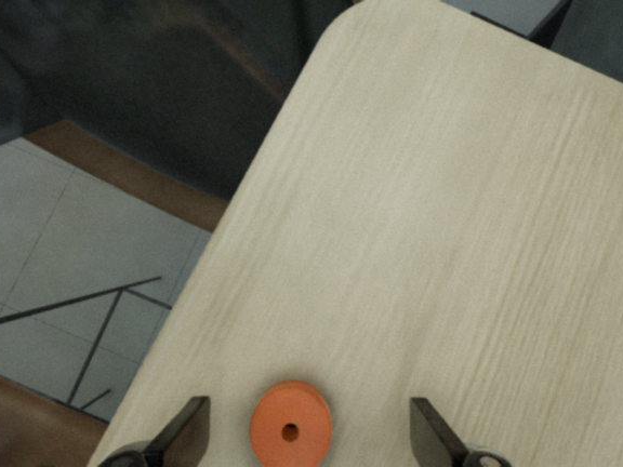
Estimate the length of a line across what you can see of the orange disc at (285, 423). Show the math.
Physical size ≈ 3.6 cm
Opposite edges: (250, 423), (330, 423)
Size in pixels = 330 - 250 = 80 px
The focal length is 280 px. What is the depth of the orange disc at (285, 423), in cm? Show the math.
Depth = focal length · physical size / size in pixels = 280 · 3.6 / 80 = 12.6 cm
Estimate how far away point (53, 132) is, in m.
0.378
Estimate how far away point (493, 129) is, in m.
0.150
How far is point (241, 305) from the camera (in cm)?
13.8
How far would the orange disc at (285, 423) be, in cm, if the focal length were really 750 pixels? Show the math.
Depth = focal length · physical size / size in pixels = 750 · 3.6 / 80 = 33.8 cm
